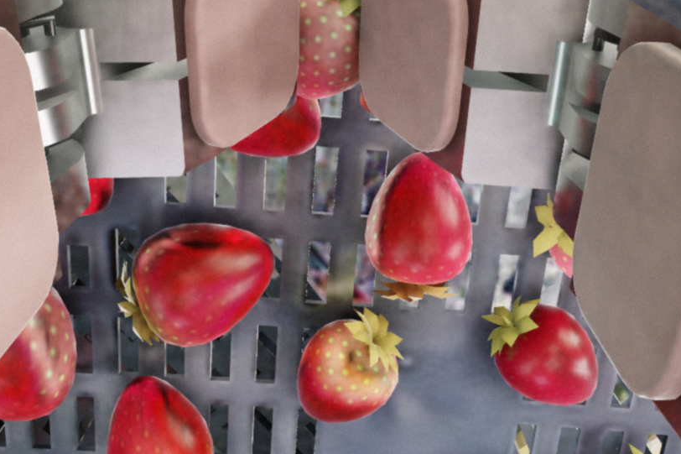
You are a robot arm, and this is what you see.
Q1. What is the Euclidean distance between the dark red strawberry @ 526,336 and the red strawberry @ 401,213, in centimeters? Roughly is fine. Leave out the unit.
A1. 5

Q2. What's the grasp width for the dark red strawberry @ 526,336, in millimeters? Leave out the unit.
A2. 27

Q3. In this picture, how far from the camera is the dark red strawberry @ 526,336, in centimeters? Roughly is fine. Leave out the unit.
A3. 20

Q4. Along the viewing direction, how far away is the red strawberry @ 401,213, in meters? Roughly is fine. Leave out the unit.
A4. 0.18

